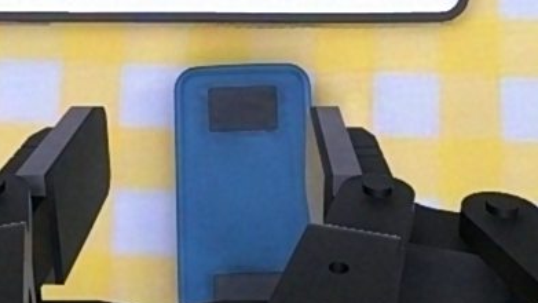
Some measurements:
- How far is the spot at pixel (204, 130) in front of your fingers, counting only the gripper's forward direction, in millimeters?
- 113 mm
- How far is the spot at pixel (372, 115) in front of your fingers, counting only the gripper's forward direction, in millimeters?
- 137 mm
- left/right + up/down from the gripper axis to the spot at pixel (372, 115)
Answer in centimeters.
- 6.1 cm to the right / 4.5 cm down
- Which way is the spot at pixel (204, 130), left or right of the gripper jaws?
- left
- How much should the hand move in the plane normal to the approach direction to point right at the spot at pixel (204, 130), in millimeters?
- 11 mm to the left / 42 mm down
